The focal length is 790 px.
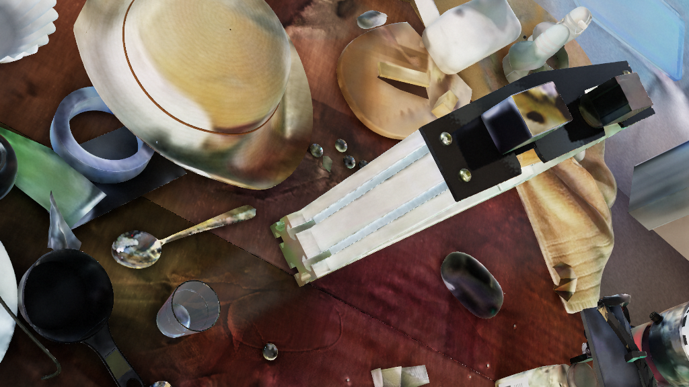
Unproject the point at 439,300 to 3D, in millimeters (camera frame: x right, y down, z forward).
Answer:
(127, 143, 1052)

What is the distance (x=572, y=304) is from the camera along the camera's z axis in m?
1.203

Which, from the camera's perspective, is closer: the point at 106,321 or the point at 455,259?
the point at 106,321

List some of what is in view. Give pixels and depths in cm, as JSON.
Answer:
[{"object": "crumpled wrapper", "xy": [60, 239], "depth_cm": 74.5}, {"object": "spoon", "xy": [127, 254], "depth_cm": 81.6}, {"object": "clear drinking glass", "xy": [194, 313], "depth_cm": 81.9}, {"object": "round wooden slab", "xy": [399, 97], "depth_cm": 114.0}]

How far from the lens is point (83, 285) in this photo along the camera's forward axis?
771mm

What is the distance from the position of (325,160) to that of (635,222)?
208.0cm

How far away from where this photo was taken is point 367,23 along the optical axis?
111.9 centimetres

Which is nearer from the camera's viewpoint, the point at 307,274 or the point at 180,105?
the point at 180,105

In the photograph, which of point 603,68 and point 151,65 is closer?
point 151,65

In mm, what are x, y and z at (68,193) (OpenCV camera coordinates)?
(-275, 0, 789)

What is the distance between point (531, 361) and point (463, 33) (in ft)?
1.585

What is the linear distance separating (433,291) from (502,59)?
1.584 ft

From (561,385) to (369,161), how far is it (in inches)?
14.90

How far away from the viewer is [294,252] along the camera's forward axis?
916 mm

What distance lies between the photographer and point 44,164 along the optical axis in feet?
2.594

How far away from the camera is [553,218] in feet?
4.107

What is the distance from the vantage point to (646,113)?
1015 millimetres

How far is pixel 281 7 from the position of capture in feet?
3.577
